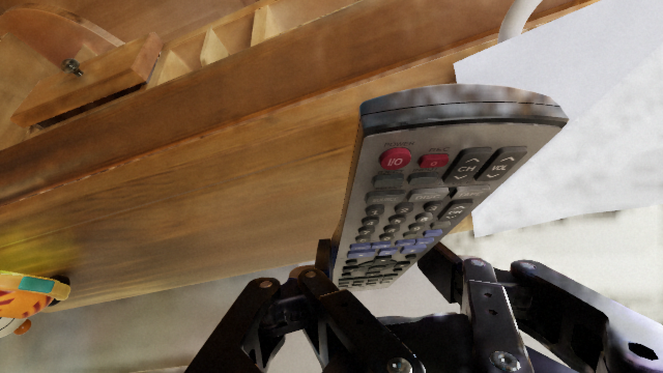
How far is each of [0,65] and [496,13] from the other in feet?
2.28

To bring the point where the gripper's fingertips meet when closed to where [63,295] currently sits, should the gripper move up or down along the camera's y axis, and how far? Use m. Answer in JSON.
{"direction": "down", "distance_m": 0.077}

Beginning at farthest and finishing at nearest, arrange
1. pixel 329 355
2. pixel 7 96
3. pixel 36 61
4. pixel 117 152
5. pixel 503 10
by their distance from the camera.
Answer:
pixel 36 61 → pixel 7 96 → pixel 117 152 → pixel 503 10 → pixel 329 355

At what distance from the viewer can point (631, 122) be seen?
0.16 metres

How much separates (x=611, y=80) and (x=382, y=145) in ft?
0.47

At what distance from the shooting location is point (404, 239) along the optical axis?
12.7 cm

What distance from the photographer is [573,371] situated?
71 millimetres

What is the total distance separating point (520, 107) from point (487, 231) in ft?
0.98

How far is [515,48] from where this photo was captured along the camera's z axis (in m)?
0.11

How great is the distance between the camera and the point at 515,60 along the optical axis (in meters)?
0.12

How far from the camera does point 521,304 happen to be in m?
0.12

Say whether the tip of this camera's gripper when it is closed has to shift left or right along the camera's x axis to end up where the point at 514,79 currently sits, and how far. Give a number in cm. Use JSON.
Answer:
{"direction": "right", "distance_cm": 5.7}

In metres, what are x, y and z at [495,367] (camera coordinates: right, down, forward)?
(0.039, 0.043, 0.065)

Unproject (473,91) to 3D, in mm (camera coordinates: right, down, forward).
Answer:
(34, -22, 66)

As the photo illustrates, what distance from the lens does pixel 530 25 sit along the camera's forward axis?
5.98 inches

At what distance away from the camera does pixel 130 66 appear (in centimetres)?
32.2

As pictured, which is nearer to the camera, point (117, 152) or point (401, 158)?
point (401, 158)

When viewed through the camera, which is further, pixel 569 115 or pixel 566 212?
pixel 566 212

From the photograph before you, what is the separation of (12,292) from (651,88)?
1.593ft

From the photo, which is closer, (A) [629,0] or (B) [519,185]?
(A) [629,0]

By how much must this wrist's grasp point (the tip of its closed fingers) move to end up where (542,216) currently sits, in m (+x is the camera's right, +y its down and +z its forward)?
(0.197, -0.006, 0.125)

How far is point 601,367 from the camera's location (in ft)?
0.27

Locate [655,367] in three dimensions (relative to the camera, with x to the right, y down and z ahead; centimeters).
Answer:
(7.9, 4.4, 6.8)

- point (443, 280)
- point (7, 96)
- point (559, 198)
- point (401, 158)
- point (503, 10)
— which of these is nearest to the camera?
point (401, 158)

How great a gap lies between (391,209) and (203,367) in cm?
7.2

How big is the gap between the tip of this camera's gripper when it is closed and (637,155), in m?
0.20
